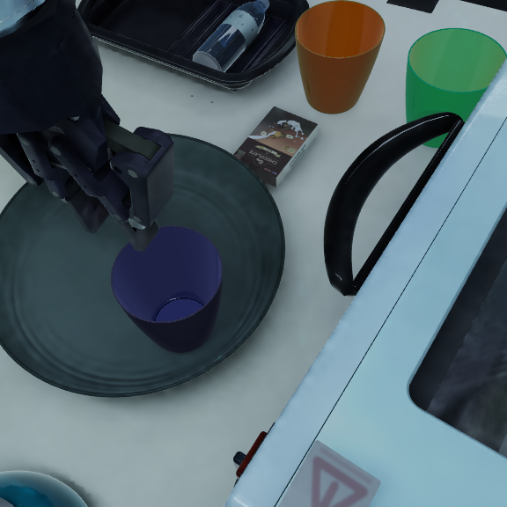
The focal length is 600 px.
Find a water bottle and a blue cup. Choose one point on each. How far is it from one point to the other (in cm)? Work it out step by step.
Water bottle: pixel (226, 49), depth ≈ 60.9 cm
Blue cup: pixel (184, 264), depth ≈ 46.5 cm
Offset in the image plane ≈ 21.9 cm
Depth offset = 60.9 - 46.5 = 14.4 cm
Distance = √(offset in the image plane² + depth offset²) = √(21.9² + 14.4²) = 26.2 cm
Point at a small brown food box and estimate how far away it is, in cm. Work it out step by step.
Position in the image: (274, 143)
Edges: (257, 126), (298, 159)
Size in the image = √((298 - 257)² + (159 - 126)²) = 53 px
Real size ≈ 5.1 cm
Distance = focal length × real size / size in the image = 600 × 5.1 / 53 = 57.7 cm
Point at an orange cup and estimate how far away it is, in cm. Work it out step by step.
Position in the image: (339, 35)
Edges: (295, 42), (373, 68)
Size in the image = √((373 - 295)² + (68 - 42)²) = 82 px
Real size ≈ 7.4 cm
Distance = focal length × real size / size in the image = 600 × 7.4 / 82 = 54.1 cm
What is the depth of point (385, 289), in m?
0.262
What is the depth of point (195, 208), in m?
0.541
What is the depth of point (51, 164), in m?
0.359
